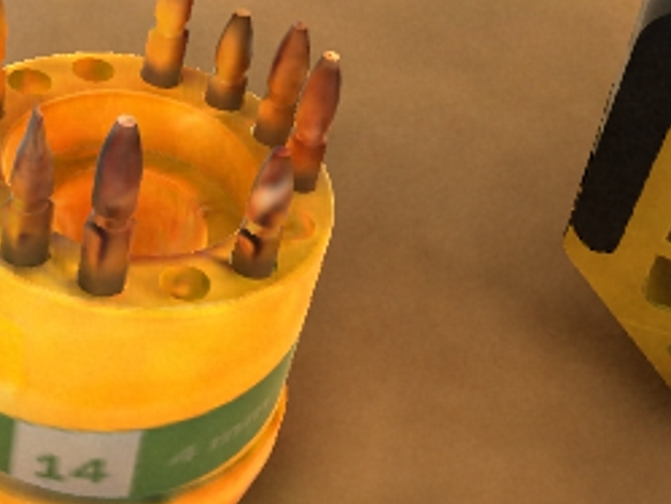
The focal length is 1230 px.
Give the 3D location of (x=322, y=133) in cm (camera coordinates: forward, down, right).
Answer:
(12.1, -1.2, -0.1)

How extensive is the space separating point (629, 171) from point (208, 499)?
55 millimetres

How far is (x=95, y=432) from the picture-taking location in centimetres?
11.7

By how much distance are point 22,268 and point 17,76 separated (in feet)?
0.100

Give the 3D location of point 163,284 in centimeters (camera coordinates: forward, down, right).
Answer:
(11.3, 0.3, -1.6)

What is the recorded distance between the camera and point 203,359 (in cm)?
11.4

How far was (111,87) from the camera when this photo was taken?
131 mm

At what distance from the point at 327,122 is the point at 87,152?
2.9 cm

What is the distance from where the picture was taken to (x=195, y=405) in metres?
0.118

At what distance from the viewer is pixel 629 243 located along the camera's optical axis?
5.47 inches

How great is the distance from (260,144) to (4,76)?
27mm

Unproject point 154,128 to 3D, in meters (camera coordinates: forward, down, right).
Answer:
(0.134, -0.014, -0.020)

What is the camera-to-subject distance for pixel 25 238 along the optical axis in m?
0.106

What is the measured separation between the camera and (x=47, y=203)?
105mm

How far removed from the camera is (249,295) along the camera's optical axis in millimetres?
112

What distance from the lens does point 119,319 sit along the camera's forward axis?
0.107m
